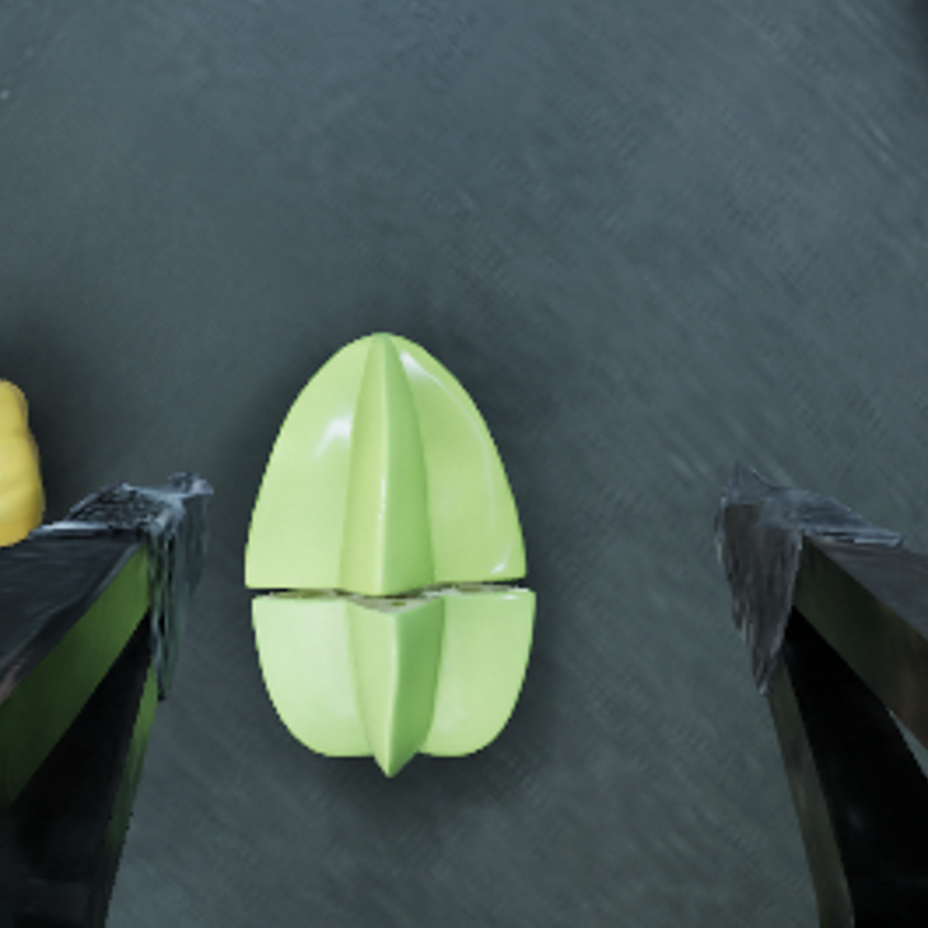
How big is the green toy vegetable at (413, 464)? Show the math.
True span ≈ 4.0 cm
Endpoints: (269, 464), (499, 464)
Span in pixels = 499 - 269 = 230 px
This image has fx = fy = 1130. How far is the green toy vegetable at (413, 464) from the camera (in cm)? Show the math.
Depth = focal length × true span / span in pixels = 1130 × 4.0 / 230 = 19.7 cm
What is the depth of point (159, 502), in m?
0.13
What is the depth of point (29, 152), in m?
0.22
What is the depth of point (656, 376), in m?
0.22
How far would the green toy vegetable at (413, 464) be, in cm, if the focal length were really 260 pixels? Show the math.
Depth = focal length × true span / span in pixels = 260 × 4.0 / 230 = 4.5 cm
